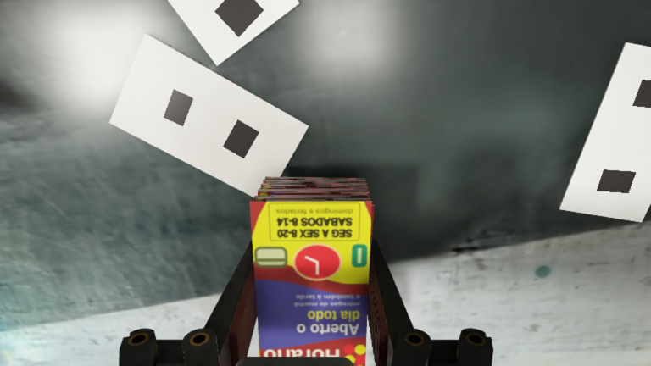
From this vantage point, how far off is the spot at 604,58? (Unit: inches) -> It's about 7.7 in away.
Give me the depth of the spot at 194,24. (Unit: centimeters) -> Estimated at 18.6 cm.
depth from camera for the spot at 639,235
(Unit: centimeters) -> Its depth is about 22.9 cm.
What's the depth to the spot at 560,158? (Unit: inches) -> I'd estimate 8.4 in.
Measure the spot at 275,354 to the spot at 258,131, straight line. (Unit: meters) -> It's about 0.110 m.
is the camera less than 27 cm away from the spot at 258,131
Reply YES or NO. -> YES
